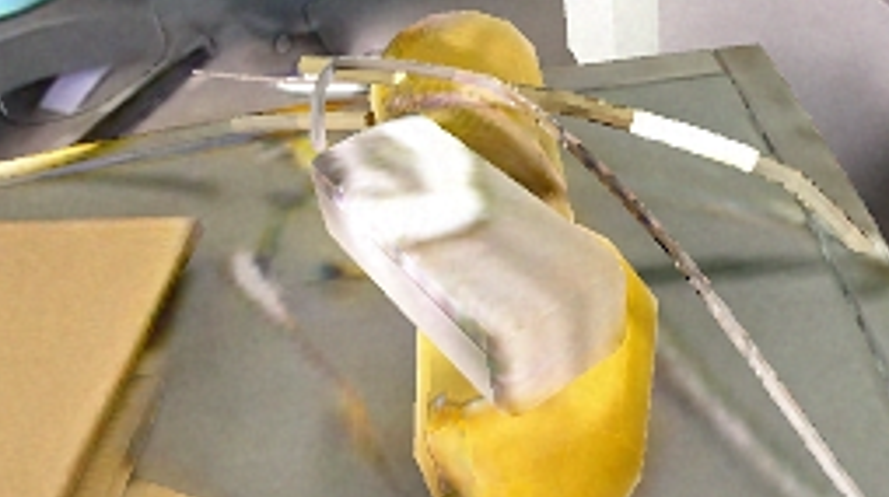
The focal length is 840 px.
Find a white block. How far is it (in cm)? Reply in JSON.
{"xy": [530, 295], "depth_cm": 13.9}
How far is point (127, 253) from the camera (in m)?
0.257
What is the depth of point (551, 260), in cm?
14.5
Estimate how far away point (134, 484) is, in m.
0.202
